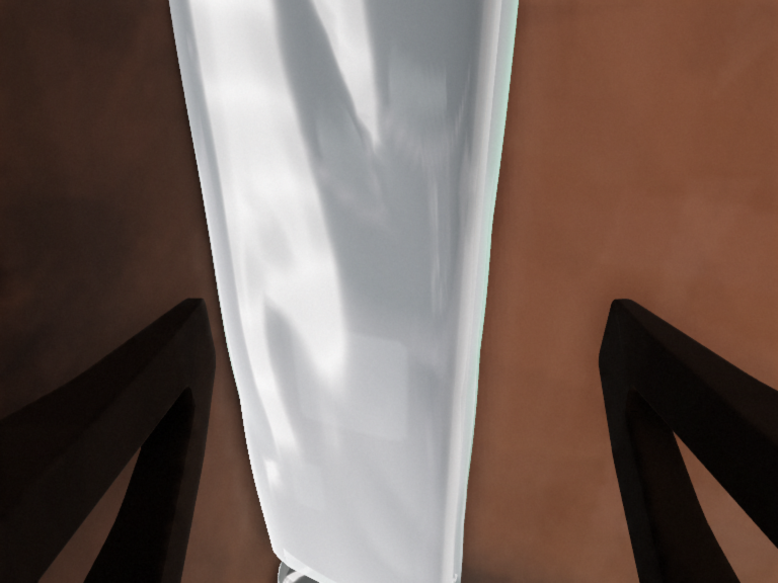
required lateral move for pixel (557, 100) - right
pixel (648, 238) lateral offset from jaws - 4.8 cm right
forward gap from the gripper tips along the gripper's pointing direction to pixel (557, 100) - 3.4 cm
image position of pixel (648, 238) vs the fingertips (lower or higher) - higher
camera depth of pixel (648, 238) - 14.3 cm
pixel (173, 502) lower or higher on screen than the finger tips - lower
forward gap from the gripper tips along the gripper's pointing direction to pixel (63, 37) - 0.7 cm
